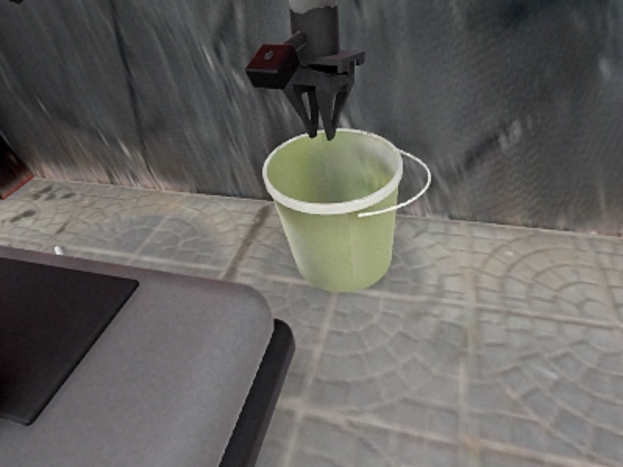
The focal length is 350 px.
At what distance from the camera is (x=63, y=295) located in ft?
1.206

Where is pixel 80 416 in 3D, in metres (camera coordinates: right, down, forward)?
(-0.185, 0.148, 0.277)

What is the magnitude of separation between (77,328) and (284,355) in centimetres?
20.9

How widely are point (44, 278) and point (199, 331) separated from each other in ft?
0.653

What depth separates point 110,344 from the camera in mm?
325

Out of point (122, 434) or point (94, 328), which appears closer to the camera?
point (122, 434)

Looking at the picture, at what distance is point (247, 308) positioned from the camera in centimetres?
34.7

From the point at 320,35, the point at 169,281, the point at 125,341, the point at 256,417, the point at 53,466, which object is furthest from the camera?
the point at 320,35

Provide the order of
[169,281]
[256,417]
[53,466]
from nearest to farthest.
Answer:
[53,466] < [256,417] < [169,281]

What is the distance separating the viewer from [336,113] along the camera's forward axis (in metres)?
0.474

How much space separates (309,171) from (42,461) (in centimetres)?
48.5

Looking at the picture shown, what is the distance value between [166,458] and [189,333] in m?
0.103

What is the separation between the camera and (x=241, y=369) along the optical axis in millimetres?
317

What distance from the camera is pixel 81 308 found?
0.352 meters

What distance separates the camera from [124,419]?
27.1cm

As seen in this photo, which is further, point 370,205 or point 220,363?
point 370,205

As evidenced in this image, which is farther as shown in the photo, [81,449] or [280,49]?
[280,49]

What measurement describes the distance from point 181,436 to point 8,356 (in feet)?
0.611

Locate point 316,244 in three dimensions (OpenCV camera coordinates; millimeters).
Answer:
(8, 19, 492)

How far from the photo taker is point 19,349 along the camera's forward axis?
32.5 cm

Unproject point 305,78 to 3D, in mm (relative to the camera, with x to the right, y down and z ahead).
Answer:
(-6, -178, 429)

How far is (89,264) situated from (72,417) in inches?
7.37

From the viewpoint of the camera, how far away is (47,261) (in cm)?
42.3
